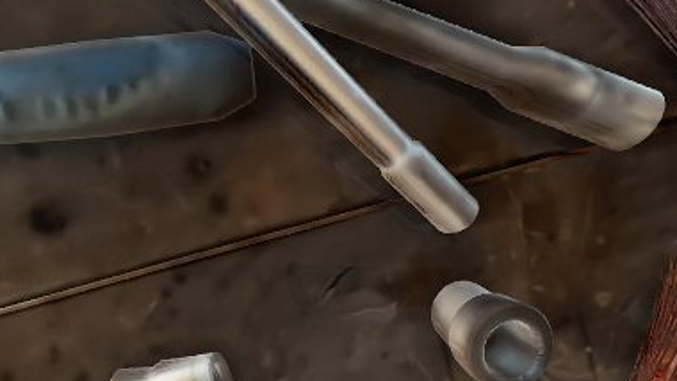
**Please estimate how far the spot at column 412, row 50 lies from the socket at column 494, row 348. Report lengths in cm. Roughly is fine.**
12 cm.

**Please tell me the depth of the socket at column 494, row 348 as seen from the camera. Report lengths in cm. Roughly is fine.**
15 cm.

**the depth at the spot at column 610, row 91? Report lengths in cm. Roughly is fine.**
14 cm.

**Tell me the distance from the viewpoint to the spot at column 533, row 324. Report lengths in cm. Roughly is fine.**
13 cm.

